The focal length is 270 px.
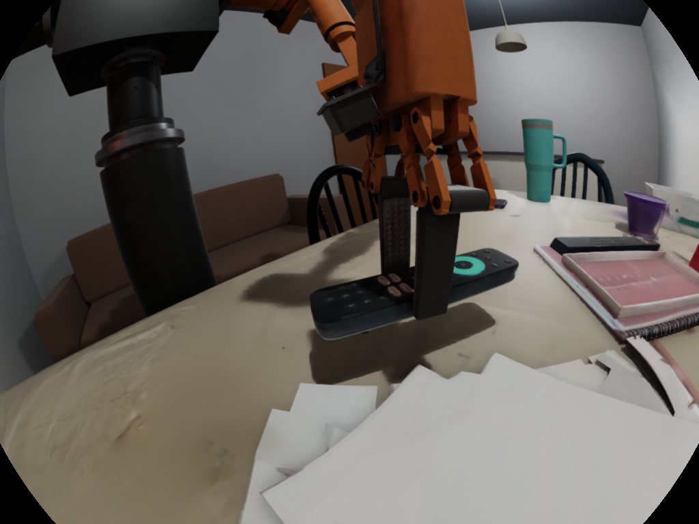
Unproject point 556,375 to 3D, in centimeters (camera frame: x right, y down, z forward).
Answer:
(14.6, 8.0, 14.1)

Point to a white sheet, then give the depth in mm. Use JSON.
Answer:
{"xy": [624, 380], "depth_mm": 106}

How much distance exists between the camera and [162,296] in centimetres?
34.8

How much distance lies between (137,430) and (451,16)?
327mm

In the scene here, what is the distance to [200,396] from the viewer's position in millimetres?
173

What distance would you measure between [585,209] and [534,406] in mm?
695

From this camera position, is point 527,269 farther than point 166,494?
Yes

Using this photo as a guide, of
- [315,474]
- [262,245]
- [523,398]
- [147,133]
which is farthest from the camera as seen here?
[262,245]

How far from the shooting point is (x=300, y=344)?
229 millimetres

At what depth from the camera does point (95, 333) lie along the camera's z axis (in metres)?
0.90

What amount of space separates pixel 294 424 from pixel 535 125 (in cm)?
79.3

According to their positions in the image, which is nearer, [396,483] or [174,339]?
[396,483]

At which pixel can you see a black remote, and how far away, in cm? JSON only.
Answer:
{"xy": [375, 298], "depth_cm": 16.4}

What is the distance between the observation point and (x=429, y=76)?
0.10m

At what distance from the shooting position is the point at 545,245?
1.081 ft

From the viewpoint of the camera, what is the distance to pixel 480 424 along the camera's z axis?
0.398ft

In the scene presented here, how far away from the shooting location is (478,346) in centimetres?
19.2

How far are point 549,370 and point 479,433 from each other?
0.263 feet

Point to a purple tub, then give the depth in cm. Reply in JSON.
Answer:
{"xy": [640, 222], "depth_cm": 30.2}

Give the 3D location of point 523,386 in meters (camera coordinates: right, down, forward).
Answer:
(0.111, 0.080, 0.136)
